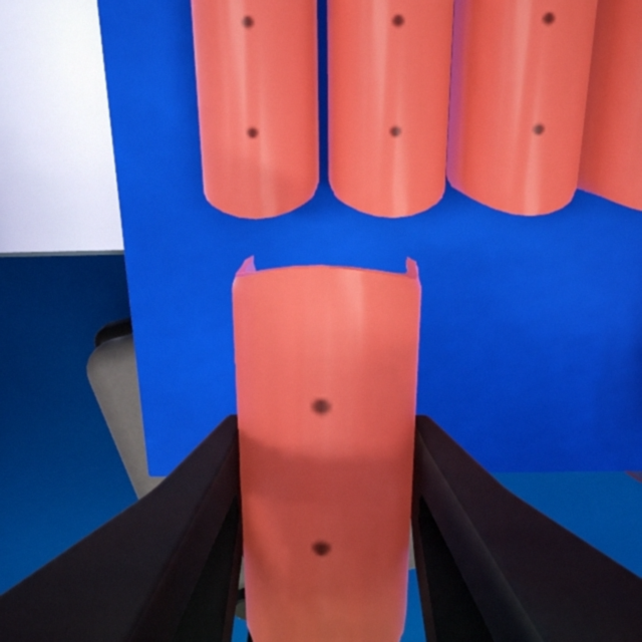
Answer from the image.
Operator: Give me the direct distance from the surface at <591, 121> to the surface at <435, 492>.
Robot: 5.0 inches.
Operator: Give me the direct distance from the surface at <166, 451> to the surface at <252, 126>.
Robot: 4.7 inches.
Operator: Give me the direct distance from the surface at <427, 558> to the surface at <618, 469>.
Robot: 5.9 inches.
Operator: Checking: how far is the surface at <618, 469> from my camera right now?
Robot: 8.9 inches.
Operator: Find which of the surface at <252, 126> and the surface at <166, 451> lies farther from the camera.
Robot: The surface at <166, 451>.
Operator: The surface at <369, 117> vs the surface at <427, 558>: is the first one nearer the camera? Return a boolean.
Robot: False
Operator: Depth estimate for the surface at <435, 492>, please.
Robot: 3.7 inches.
